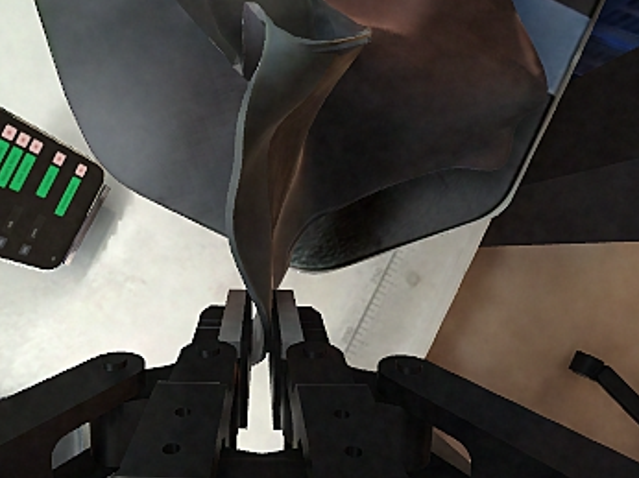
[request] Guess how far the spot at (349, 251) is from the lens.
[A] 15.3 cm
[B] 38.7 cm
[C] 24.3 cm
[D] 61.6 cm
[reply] C
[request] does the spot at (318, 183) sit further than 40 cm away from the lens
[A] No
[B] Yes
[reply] A
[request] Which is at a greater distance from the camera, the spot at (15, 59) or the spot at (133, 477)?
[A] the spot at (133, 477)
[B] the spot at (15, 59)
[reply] B
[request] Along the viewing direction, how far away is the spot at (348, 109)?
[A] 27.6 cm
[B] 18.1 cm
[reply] B
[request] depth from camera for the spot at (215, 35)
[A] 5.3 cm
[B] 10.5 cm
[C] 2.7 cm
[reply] B
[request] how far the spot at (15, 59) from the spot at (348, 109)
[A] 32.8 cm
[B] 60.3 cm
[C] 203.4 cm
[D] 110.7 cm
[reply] A
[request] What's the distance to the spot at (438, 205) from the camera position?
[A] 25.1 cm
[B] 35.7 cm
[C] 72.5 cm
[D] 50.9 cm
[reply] A
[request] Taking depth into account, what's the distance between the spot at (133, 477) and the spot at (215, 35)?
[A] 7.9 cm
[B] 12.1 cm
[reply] A
